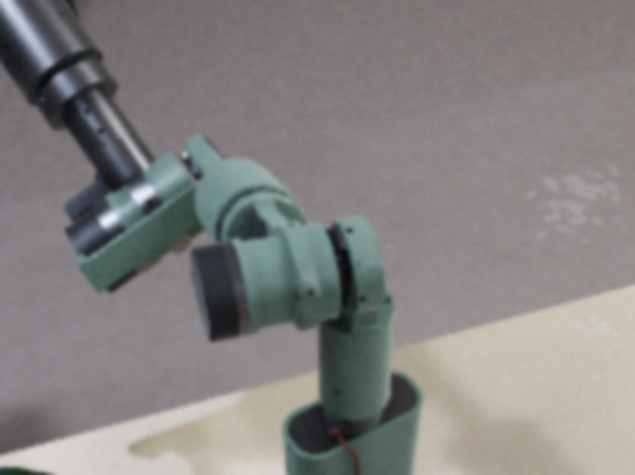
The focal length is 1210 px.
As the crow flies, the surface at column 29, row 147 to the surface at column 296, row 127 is 0.61m.
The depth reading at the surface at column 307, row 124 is 2.79m.
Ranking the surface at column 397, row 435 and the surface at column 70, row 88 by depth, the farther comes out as the surface at column 70, row 88.
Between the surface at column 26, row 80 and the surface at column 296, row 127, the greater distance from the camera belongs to the surface at column 296, row 127.
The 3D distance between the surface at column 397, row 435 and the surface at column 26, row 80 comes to 0.42m.
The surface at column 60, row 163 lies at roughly 2.69m from the camera.
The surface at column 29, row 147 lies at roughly 2.73m from the camera.
